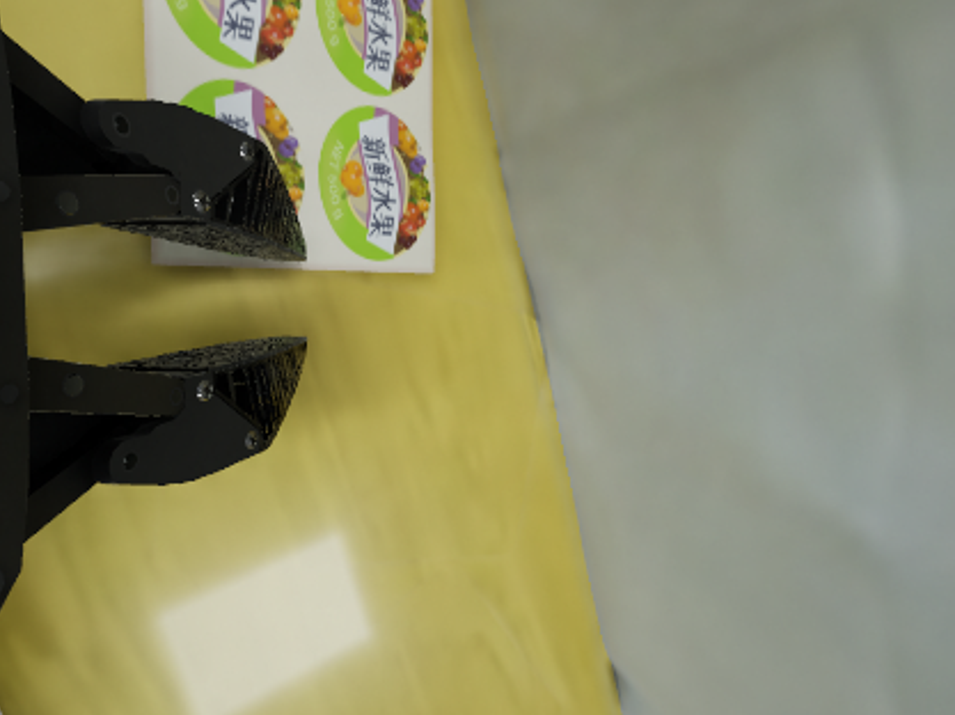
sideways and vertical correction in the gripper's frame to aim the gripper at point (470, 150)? 5.2 cm to the right and 7.2 cm up
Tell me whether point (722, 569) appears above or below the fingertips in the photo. below
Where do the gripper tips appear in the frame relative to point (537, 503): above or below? above
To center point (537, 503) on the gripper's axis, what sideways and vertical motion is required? 8.4 cm to the right and 11.0 cm down
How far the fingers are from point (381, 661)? 17.9 cm
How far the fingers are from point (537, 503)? 17.3 cm
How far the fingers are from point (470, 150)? 11.9 cm
